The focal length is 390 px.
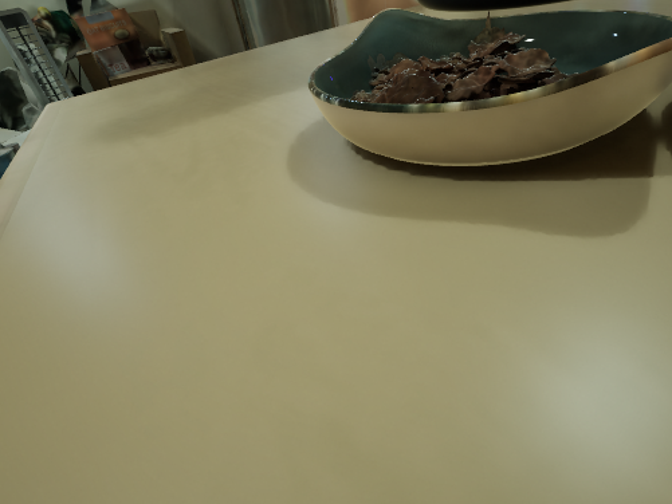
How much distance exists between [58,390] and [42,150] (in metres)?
0.29

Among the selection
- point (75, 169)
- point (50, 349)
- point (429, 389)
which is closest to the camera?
point (429, 389)

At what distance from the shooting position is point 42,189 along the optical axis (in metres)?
0.25

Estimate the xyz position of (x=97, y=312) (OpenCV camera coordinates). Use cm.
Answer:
(-8.4, 2.1, 13.8)

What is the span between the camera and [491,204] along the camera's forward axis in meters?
0.15

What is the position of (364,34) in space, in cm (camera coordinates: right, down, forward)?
(2.0, -15.1, 27.0)

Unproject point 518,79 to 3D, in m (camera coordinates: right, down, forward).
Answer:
(0.085, -0.081, 0.182)

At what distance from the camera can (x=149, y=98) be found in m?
0.42

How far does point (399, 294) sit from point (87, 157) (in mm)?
275

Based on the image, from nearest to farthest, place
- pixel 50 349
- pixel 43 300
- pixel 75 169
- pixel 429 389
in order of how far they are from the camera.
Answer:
pixel 429 389, pixel 50 349, pixel 43 300, pixel 75 169

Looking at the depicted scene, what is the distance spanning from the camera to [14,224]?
0.698 feet

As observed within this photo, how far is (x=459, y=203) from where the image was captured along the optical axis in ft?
0.51

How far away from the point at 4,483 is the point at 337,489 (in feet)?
0.26

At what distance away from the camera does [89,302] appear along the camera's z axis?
0.473 feet

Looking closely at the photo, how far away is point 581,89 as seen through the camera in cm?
12.7

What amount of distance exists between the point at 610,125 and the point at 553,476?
0.475 feet

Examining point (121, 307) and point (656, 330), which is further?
point (121, 307)

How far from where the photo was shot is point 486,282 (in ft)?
0.39

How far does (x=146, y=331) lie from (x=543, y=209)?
0.14 metres

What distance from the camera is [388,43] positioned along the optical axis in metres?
0.27

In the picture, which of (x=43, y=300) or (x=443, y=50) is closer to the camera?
(x=43, y=300)

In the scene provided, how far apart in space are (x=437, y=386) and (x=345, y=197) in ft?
0.33

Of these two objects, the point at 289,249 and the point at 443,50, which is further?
the point at 443,50
